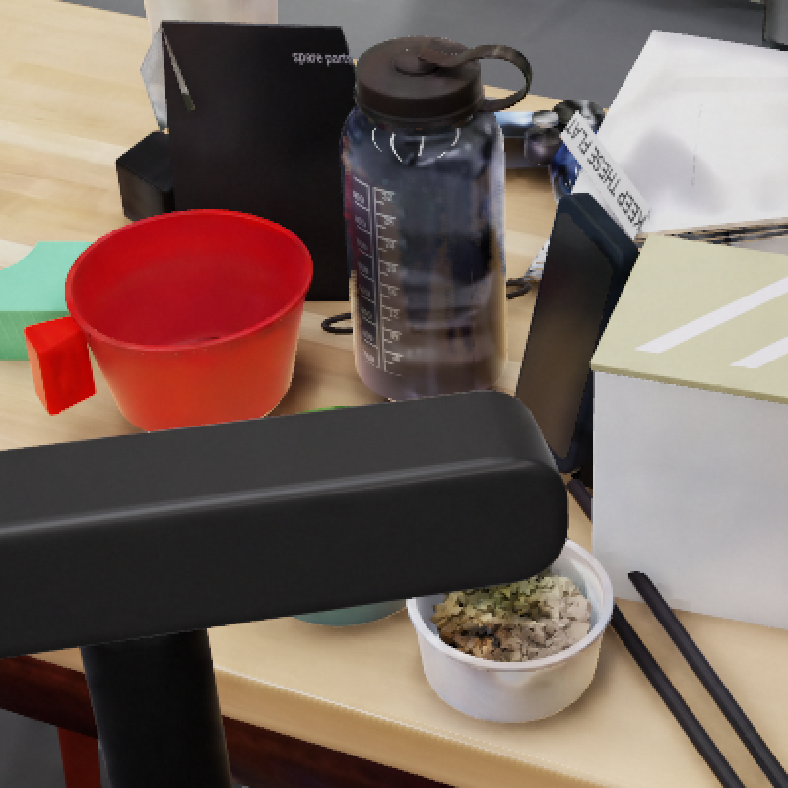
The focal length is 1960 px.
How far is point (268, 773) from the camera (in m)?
1.051
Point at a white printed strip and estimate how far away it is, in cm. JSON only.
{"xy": [599, 162], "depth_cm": 126.1}
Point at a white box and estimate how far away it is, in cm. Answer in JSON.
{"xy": [771, 483], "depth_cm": 95.3}
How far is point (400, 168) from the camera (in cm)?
104.6
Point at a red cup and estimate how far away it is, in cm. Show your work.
Position in the image: (225, 300)
Edges: (25, 338), (303, 304)
Size in the image = √((303 − 25)² + (338 − 304)²) = 280 px
Real size ≈ 15.4 cm
Distance from the camera = focal length × real size ÷ size in the image = 1960 × 15.4 ÷ 280 = 107.8 cm
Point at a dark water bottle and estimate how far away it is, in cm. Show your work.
Position in the image: (412, 282)
Edges: (347, 254), (506, 250)
Size in the image = √((506 − 347)² + (254 − 250)²) = 159 px
Real size ≈ 9.0 cm
Distance from the camera = focal length × real size ÷ size in the image = 1960 × 9.0 ÷ 159 = 110.9 cm
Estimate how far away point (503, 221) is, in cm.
110.4
